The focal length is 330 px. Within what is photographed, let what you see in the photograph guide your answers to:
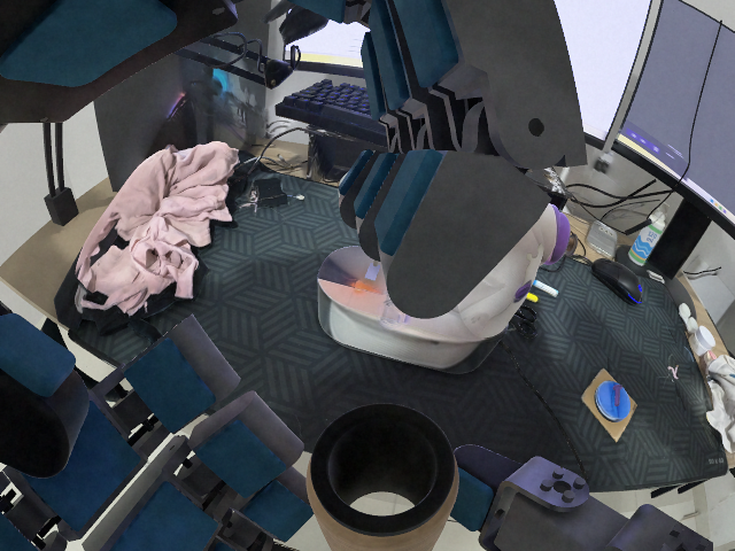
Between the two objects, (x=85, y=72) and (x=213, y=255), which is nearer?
(x=85, y=72)

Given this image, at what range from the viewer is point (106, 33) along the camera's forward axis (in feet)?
0.21

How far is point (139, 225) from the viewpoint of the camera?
37.0cm

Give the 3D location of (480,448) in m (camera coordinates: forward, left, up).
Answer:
(0.105, -0.042, -0.064)

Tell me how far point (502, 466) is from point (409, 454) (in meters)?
0.04

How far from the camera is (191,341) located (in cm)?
8.0

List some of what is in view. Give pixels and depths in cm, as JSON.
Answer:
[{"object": "scissors", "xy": [524, 320], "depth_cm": 37.1}, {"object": "silver box", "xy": [598, 235], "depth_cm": 59.2}, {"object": "tan tube", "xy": [411, 450], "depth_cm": 8.1}]

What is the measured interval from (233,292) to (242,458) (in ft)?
0.97

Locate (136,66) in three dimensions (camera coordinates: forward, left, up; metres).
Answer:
(0.102, 0.105, 0.095)

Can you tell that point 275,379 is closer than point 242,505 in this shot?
No

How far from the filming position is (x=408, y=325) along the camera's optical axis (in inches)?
10.87

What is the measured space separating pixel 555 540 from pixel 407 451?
53mm

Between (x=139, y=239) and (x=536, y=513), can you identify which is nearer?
(x=536, y=513)

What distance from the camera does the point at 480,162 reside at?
0.05 meters

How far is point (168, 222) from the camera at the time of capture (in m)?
0.36

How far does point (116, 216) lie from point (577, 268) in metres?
0.74

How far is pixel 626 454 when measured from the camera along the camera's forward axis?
0.25m

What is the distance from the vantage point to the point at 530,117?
0.140 ft
